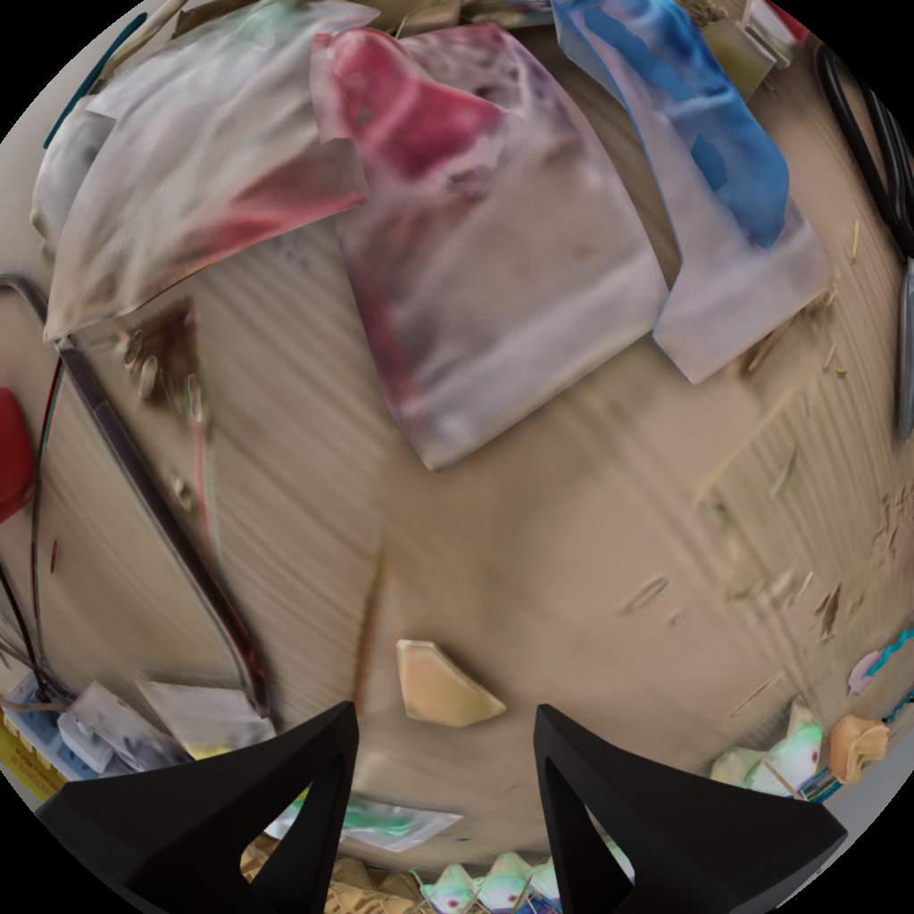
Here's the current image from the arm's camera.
**Determine the axial distance between the fingertips and the point at (794, 701).**
1.7 centimetres.

**Determine the axial distance between the fingertips and the small plastic bag seen at (362, 821).**
2.3 centimetres.

**Determine the axial distance between the fingertips and the point at (402, 881).**
6.3 centimetres.

**Determine the axial distance between the fingertips and the point at (104, 706).**
0.8 centimetres.

**Where does the small plastic bag seen at (362, 821) sit laterally compared with the fingertips?**
3.8 centimetres left.

